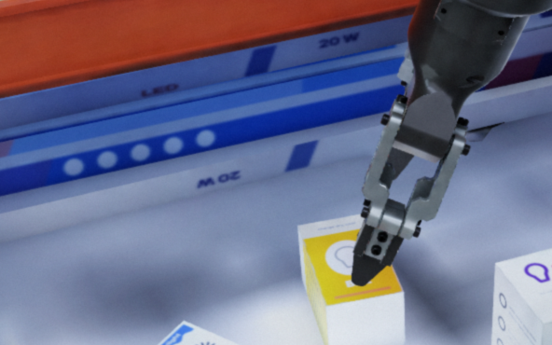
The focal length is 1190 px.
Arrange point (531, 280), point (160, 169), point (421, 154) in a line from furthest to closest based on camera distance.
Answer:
point (160, 169) → point (531, 280) → point (421, 154)

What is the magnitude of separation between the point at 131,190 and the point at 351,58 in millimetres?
253

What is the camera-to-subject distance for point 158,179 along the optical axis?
105.5cm

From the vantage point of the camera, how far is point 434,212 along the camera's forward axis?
559mm

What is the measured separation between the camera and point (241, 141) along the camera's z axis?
108.8 cm

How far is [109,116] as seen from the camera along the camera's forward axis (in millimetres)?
1091

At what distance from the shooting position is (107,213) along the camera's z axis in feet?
3.469

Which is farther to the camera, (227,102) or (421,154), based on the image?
(227,102)

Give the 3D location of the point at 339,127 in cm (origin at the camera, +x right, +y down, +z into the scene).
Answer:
(5.9, -4.2, 110.1)

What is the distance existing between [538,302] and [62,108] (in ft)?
1.674

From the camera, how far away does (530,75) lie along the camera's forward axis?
1.144 meters

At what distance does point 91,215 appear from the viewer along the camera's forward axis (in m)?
1.054

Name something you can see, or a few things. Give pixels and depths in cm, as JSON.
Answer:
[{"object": "long tube light box", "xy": [242, 163], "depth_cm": 107.4}]

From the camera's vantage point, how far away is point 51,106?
108.3 centimetres

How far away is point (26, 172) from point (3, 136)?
53 mm

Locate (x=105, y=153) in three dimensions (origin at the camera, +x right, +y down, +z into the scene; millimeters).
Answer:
(-150, -17, 1053)

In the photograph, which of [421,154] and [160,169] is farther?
[160,169]

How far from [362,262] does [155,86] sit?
0.535 meters
